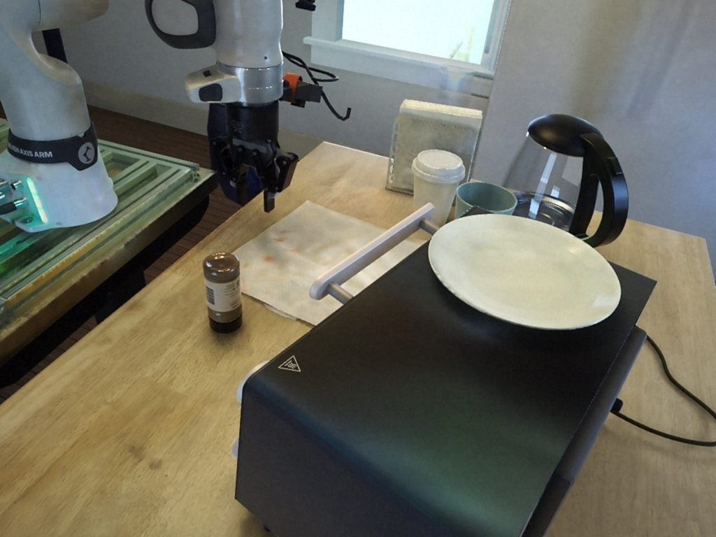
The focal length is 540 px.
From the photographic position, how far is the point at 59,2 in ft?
2.364

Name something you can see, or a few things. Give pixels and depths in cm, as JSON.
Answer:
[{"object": "white lidded cup", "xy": [435, 166], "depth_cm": 88.8}, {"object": "white plate", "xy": [489, 273], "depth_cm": 50.2}, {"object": "white paper napkins", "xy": [421, 111], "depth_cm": 94.8}, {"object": "spice bottle", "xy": [221, 282], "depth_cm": 65.7}, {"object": "black power cord", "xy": [625, 419], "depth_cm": 62.7}]

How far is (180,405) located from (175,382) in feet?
0.119

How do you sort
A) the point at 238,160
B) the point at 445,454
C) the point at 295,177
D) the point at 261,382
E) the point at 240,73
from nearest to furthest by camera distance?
1. the point at 445,454
2. the point at 261,382
3. the point at 240,73
4. the point at 238,160
5. the point at 295,177

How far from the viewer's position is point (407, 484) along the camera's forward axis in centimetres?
33.0

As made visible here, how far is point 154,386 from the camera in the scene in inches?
24.82

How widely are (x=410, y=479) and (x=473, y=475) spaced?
0.040 m

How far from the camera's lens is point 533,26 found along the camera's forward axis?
159.9cm

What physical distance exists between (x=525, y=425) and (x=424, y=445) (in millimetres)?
75

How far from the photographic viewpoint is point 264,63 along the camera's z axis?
2.294ft

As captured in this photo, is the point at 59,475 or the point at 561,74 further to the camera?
the point at 561,74

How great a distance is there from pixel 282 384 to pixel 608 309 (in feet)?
0.916

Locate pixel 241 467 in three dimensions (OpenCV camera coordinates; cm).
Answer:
(-9.9, 16.9, 45.7)

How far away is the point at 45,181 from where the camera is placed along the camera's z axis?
82.1 centimetres

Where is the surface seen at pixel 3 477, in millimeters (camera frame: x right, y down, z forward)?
(-347, 205, 526)

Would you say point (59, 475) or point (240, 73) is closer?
point (59, 475)

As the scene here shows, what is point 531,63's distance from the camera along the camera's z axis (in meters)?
1.655

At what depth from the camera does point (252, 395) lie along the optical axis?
0.384m
